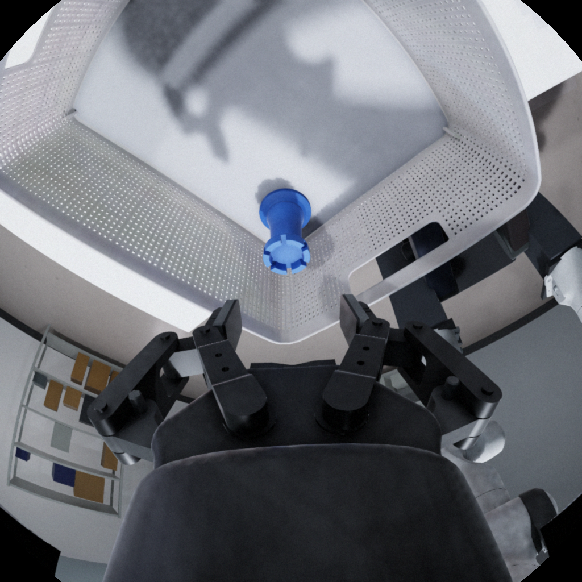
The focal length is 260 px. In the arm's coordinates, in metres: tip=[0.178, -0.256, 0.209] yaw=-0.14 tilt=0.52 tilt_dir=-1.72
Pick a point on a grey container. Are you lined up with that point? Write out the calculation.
Grey container: at (335, 109)
Going straight down, the gripper lands at: (285, 194)
Offset right in the picture ~ 0.047 m
Offset up in the picture ~ 0.087 m
Picture right, in the arm's axes = (cos(yaw), sin(yaw)) = (cos(-0.14), sin(-0.14)) = (0.990, -0.140)
Picture up, in the arm's axes = (-sin(yaw), cos(yaw)) = (0.140, 0.990)
Move = offset right * picture right + offset up * picture up = 0.047 * (0.990, -0.140) + 0.087 * (0.140, 0.990) = (0.059, 0.080) m
Goal = tip + move = (0.178, -0.256) + (0.059, 0.080) = (0.237, -0.176) m
Distance to move = sqrt(0.059**2 + 0.080**2) = 0.099 m
Lined up (within 0.02 m)? 0.099 >= 0.02, so no
